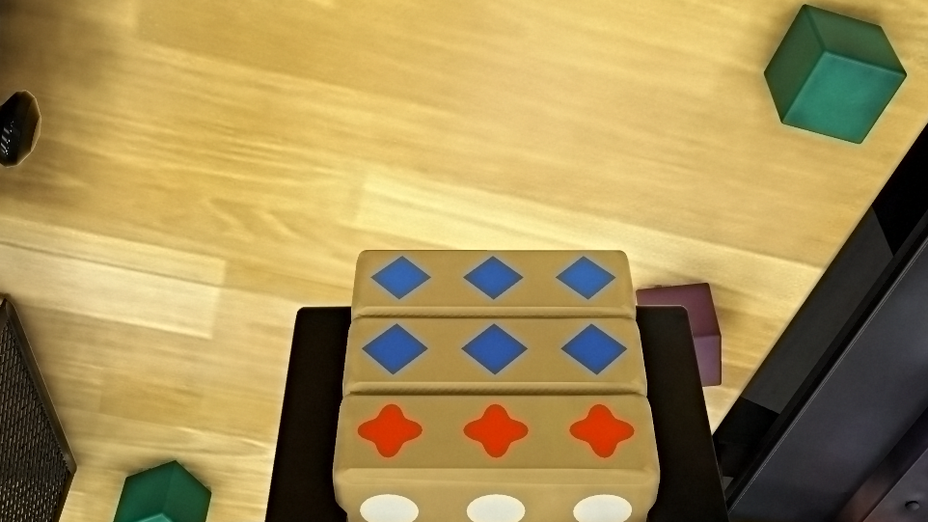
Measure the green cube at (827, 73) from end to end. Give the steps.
Real size ≈ 3.6 cm
Endpoints: (772, 57), (895, 93)
Size in pixels = √((895 - 772)² + (93 - 57)²) = 128 px
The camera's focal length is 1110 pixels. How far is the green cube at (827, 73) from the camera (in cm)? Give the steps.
Depth = focal length × real size / size in pixels = 1110 × 3.6 / 128 = 31.2 cm
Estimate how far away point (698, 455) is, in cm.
10.7
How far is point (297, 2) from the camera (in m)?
0.313
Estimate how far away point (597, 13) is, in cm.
31.5
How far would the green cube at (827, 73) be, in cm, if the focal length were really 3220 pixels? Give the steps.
Depth = focal length × real size / size in pixels = 3220 × 3.6 / 128 = 90.6 cm
